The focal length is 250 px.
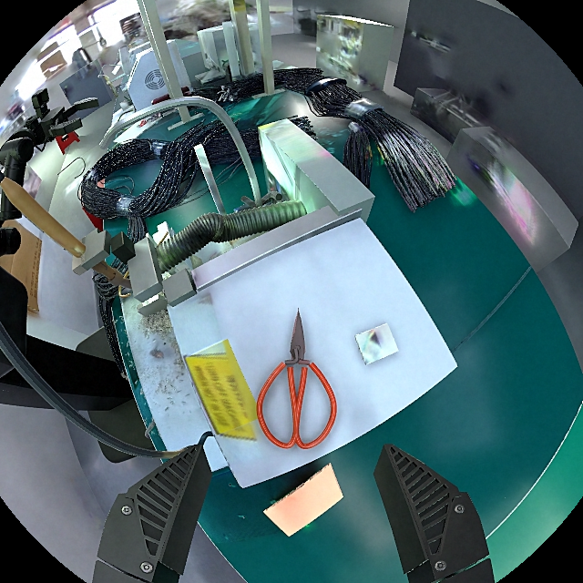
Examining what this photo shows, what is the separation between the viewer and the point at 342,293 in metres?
0.229

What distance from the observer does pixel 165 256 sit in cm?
28.1

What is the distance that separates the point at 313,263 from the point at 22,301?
0.528 metres

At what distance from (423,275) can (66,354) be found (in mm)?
938

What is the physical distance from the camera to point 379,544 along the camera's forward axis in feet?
0.760

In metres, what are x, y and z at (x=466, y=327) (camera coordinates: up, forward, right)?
(-0.066, 0.370, 0.324)

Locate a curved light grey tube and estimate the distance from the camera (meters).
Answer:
[169, 104], 0.142 meters

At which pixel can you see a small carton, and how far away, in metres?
[314,504], 0.192 metres

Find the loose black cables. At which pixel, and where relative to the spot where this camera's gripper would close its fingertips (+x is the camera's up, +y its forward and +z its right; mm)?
(235,92), offset (815, 560, -206)

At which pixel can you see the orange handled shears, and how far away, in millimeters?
(300, 346), 203 millimeters

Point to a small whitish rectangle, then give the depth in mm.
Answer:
[374, 346], 205 mm

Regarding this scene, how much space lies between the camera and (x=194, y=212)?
48.6 centimetres

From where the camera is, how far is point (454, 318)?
37.9cm

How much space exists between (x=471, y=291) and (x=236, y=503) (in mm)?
565

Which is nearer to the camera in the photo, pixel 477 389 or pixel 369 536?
pixel 369 536

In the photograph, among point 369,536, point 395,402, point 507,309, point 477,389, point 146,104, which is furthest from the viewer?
point 146,104

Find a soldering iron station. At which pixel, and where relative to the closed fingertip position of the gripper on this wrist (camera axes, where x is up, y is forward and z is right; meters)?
(150, 276), offset (0.101, 0.106, -0.145)

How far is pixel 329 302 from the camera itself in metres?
0.226

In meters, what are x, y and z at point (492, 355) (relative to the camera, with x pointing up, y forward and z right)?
(-0.122, 0.346, 0.381)

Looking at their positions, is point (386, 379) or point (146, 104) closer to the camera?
point (386, 379)

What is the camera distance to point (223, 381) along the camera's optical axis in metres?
0.200

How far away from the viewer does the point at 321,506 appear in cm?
19.0

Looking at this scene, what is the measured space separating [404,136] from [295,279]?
1.844ft
